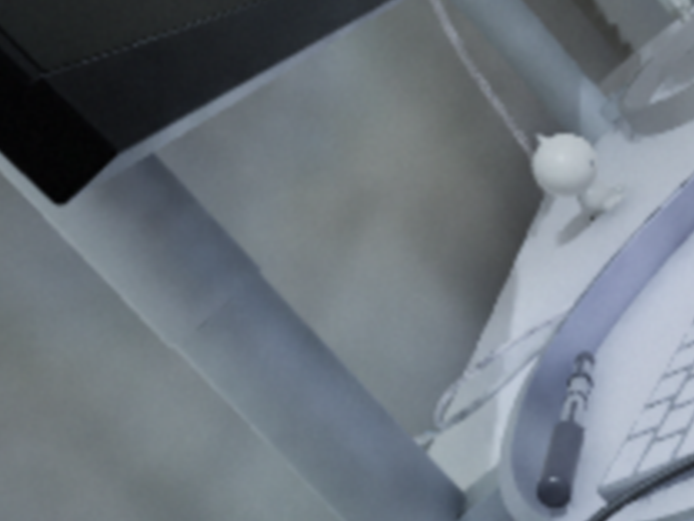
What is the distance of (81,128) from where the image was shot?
25.1 centimetres

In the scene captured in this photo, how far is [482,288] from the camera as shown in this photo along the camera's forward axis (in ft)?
3.369

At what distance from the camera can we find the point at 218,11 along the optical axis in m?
0.371

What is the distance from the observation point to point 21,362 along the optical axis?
24.71 inches

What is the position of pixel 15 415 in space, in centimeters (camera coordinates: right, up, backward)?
(-13.0, -6.2, -60.5)

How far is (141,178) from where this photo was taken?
1.864 feet

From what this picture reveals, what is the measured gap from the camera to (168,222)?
22.35 inches

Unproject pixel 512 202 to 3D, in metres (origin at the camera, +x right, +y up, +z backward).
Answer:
(0.138, 0.049, -1.183)

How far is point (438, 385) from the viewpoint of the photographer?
2.908ft

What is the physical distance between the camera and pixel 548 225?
41.29 inches

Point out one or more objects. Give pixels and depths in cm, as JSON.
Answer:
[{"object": "pen", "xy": [555, 492], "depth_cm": 54.1}, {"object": "white figurine", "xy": [572, 161], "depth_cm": 91.5}]
